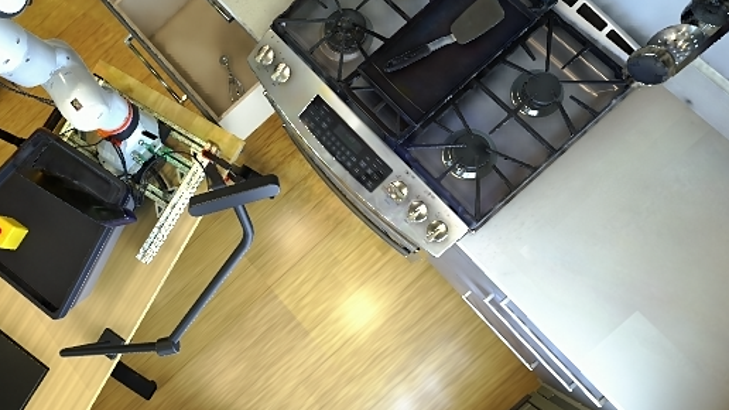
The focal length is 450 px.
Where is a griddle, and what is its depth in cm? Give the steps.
Location: (438, 69)
Edge pixels: (419, 11), (475, 74)
Span in pixels = √((475 - 419)² + (74 - 11)²) = 84 px
Real span ≈ 22.0 cm
Depth = focal length × real span / span in pixels = 450 × 22.0 / 84 = 117.9 cm
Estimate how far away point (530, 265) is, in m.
1.098
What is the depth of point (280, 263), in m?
2.101
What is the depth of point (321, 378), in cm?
200.7
